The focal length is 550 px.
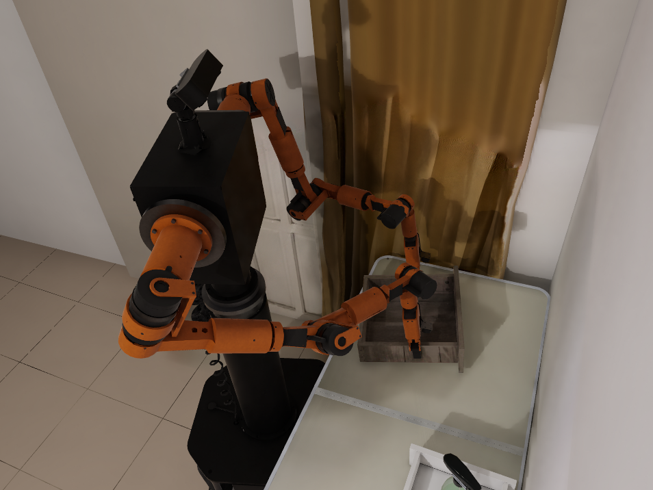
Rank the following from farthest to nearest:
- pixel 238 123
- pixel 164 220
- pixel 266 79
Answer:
1. pixel 266 79
2. pixel 238 123
3. pixel 164 220

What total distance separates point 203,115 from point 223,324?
1.593ft

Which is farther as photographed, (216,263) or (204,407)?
(204,407)

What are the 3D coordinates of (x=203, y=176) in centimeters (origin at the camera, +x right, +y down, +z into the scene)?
(-23.5, -13.2, 106.3)

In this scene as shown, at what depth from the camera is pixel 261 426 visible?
176.6 cm

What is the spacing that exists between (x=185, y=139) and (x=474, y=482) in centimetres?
92.2

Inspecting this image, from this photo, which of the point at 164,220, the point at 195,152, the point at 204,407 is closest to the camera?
the point at 164,220

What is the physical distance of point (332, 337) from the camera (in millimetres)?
1096

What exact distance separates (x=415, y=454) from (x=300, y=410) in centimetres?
61.6

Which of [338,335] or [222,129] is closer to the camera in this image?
[338,335]

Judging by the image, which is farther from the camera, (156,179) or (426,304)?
(426,304)

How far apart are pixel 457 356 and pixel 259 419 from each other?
650mm

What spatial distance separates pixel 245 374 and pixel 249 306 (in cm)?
28.2

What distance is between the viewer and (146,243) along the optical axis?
1.10m

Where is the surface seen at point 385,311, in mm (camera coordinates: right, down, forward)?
(187, 211, 1757)

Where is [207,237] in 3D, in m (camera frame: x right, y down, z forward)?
(-0.227, -0.015, 1.061)

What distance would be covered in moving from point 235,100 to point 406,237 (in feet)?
2.04

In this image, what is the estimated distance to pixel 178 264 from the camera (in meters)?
0.98

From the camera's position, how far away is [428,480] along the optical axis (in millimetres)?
1355

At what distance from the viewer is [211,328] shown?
3.397 feet

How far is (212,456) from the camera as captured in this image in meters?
1.77

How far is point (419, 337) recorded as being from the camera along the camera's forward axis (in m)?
1.48

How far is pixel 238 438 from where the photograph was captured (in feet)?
5.94
